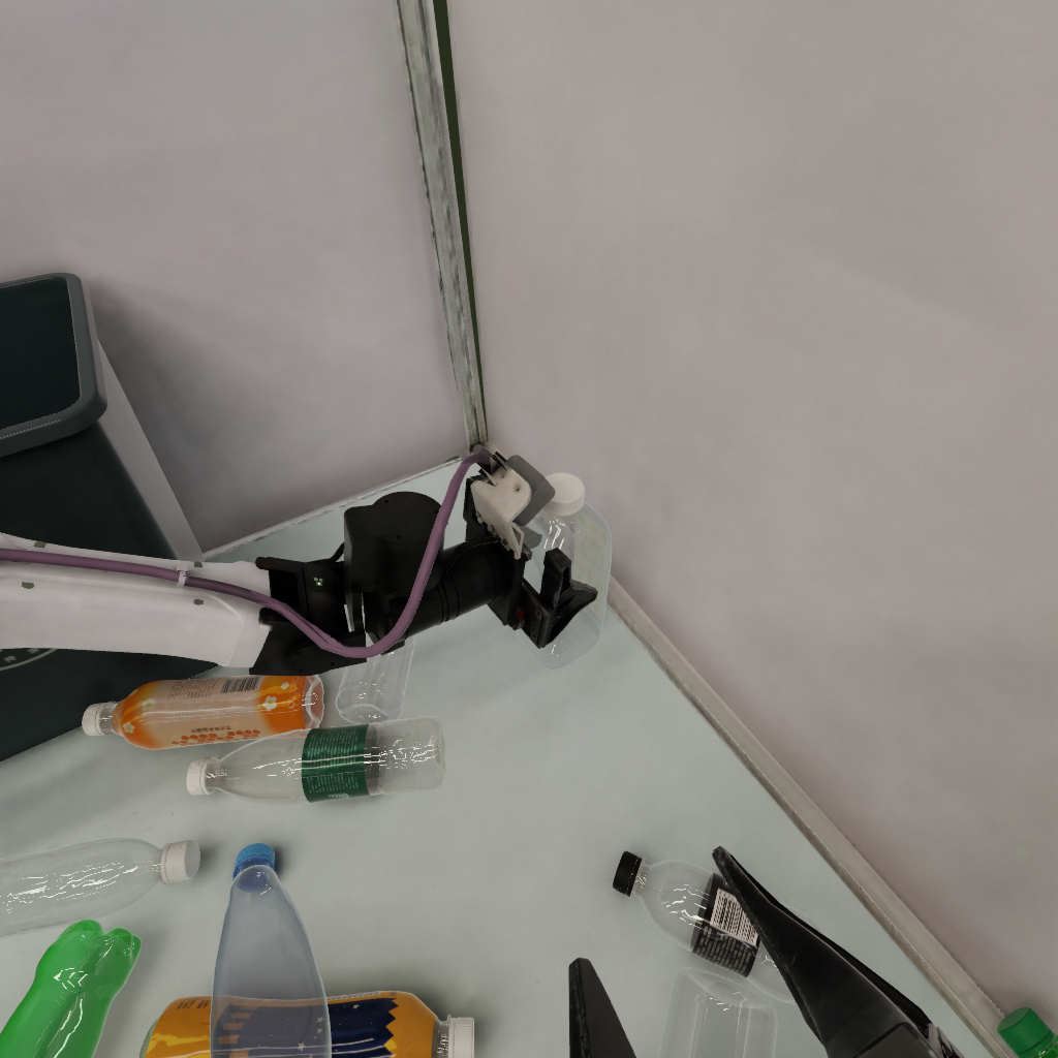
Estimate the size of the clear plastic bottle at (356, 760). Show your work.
Real size ≈ 22.3 cm
Opposite edges: (200, 777), (446, 751)
Apparent size = √((446 - 200)² + (777 - 751)²) = 247 px
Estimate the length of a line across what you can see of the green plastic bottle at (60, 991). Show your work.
Real size ≈ 5.7 cm
Opposite edges: (34, 979), (108, 1013)
Apparent size = √((108 - 34)² + (1013 - 979)²) = 81 px
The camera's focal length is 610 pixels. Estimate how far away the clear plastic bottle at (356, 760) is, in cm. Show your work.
Distance from the camera = focal length × real size / apparent size = 610 × 22.3 / 247 = 55.1 cm
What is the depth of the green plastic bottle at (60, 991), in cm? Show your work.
Distance from the camera = focal length × real size / apparent size = 610 × 5.7 / 81 = 42.9 cm
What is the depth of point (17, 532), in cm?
45.4
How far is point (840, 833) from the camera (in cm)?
55.8
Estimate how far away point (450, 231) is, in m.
0.72
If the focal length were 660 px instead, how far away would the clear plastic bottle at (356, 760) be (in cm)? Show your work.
Distance from the camera = focal length × real size / apparent size = 660 × 22.3 / 247 = 59.6 cm
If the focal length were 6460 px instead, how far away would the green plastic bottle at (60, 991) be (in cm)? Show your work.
Distance from the camera = focal length × real size / apparent size = 6460 × 5.7 / 81 = 454.6 cm
